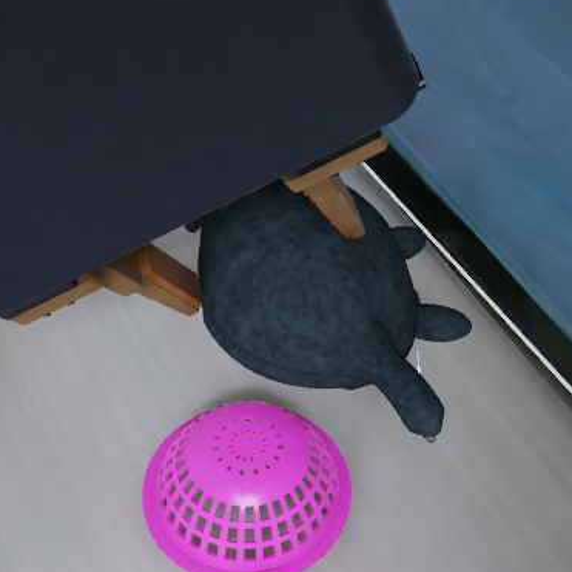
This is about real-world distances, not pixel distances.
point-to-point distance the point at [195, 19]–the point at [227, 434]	177 millimetres
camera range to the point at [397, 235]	330 millimetres
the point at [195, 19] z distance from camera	164 millimetres
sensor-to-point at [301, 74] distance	185 millimetres
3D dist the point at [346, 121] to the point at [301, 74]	22 millimetres
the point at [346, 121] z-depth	204 millimetres
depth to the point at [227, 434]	311 millimetres
